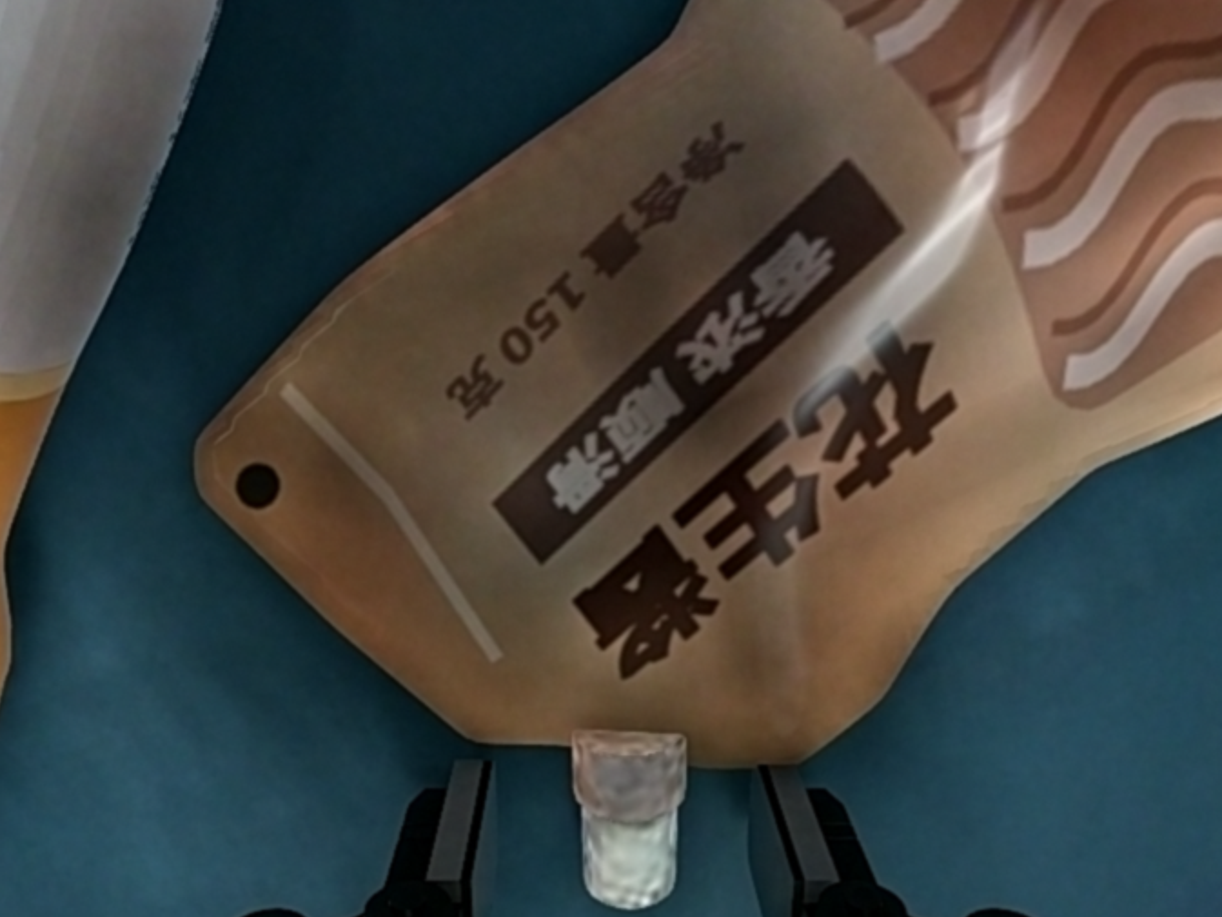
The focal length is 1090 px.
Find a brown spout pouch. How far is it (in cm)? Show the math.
Position in the image: (465, 453)
Endpoints: (680, 15), (1044, 510)
Apparent size = sqrt((1044 - 680)^2 + (510 - 15)^2) = 614 px
Real size: about 8.8 cm
Depth = focal length * real size / apparent size = 1090 * 8.8 / 614 = 15.6 cm
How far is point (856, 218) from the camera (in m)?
0.137
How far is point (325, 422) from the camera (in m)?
0.168
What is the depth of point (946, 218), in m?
0.135
